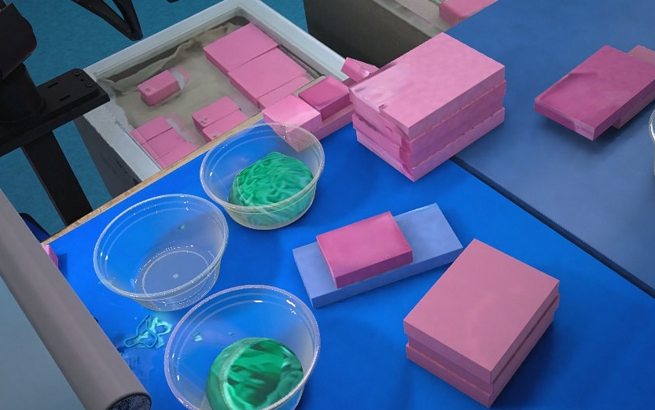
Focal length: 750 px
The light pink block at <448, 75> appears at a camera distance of 85.1 centimetres.
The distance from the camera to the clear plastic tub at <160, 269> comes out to 80.9 centimetres.
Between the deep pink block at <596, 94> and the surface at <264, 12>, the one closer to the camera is the deep pink block at <596, 94>.
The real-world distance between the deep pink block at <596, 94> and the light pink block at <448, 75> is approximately 17.9 centimetres.
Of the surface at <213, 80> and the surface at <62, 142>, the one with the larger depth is the surface at <62, 142>.
